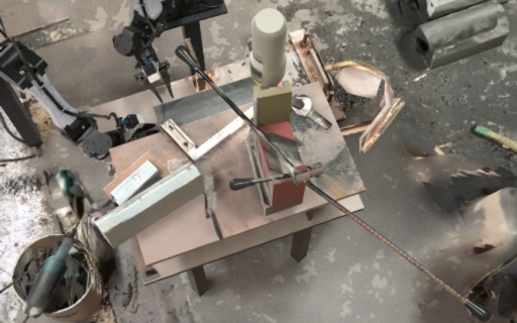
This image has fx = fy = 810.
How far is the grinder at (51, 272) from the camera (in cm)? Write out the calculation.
Actual size ≈ 7.0 cm
Edge pixels: (41, 267), (62, 278)
Size in the image = √((62 - 41)² + (278 - 267)²) = 24 px
Depth = focal length × actual size / size in the image = 810 × 7.0 / 24 = 236.2 cm
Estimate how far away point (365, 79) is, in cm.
232.4
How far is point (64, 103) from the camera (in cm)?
212.6
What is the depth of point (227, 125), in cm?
211.8
